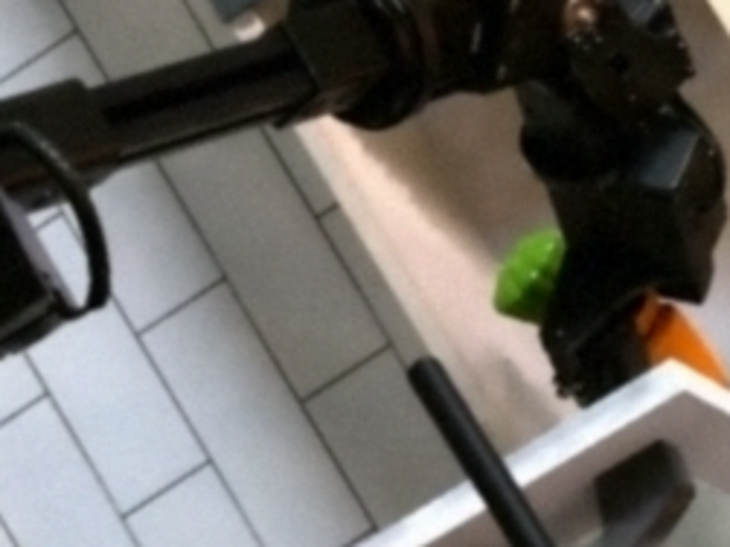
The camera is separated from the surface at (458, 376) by 199 cm.
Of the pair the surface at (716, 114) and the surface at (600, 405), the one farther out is the surface at (716, 114).
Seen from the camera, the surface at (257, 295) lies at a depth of 211 cm.
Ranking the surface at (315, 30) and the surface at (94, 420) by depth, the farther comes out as the surface at (94, 420).
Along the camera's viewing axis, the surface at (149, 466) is 212 cm out.
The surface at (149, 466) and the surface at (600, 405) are 43 cm apart.
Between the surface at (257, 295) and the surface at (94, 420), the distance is 7 cm.
